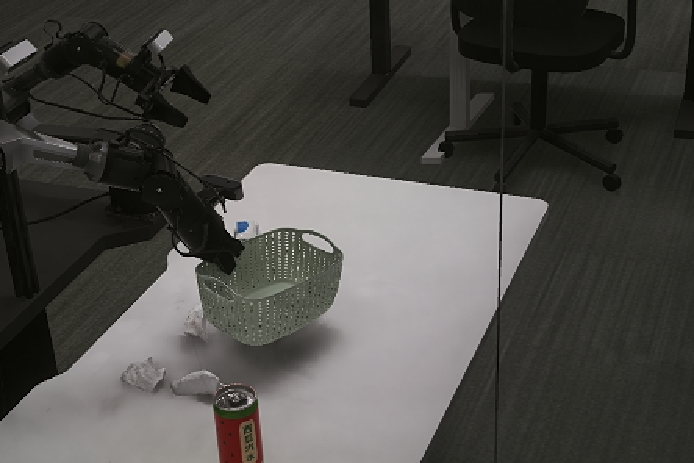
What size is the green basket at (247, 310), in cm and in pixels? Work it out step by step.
Physical size ≈ 23.0 cm
Opposite edges: (206, 317), (340, 250)
Apparent size = sqrt((340 - 206)^2 + (317 - 250)^2) = 150 px
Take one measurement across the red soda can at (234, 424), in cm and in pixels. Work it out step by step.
Physical size ≈ 5.5 cm
Opposite edges: (215, 426), (259, 422)
Apparent size = sqrt((259 - 215)^2 + (426 - 422)^2) = 44 px
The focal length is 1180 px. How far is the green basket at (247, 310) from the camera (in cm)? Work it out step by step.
Depth = focal length * physical size / apparent size = 1180 * 23.0 / 150 = 180.9 cm
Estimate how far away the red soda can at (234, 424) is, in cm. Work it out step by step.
Depth = focal length * physical size / apparent size = 1180 * 5.5 / 44 = 147.5 cm
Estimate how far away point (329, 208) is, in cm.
220.7
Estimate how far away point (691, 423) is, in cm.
274.9
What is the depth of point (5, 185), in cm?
184.9
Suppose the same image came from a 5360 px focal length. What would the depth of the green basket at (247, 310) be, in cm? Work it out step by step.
Depth = focal length * physical size / apparent size = 5360 * 23.0 / 150 = 821.9 cm
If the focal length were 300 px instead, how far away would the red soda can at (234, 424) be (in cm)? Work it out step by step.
Depth = focal length * physical size / apparent size = 300 * 5.5 / 44 = 37.5 cm
